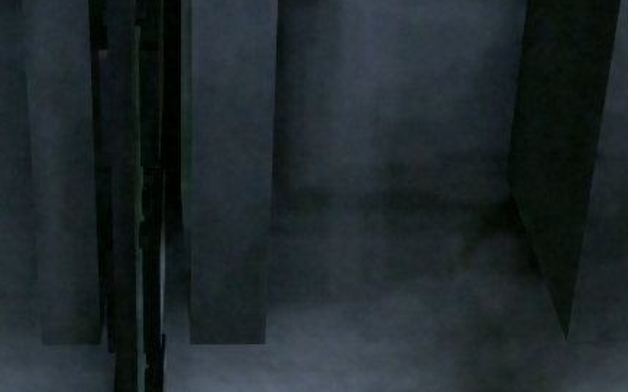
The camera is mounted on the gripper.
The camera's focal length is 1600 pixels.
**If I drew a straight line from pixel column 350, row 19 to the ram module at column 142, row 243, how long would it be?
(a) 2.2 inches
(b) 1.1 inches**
b

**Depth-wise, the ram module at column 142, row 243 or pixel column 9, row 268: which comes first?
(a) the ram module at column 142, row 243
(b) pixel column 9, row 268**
a

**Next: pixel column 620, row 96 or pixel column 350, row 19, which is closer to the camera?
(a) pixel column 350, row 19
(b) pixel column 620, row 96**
b

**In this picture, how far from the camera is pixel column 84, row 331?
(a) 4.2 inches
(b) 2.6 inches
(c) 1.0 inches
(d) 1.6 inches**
a

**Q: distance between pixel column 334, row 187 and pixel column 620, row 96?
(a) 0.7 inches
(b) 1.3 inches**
b

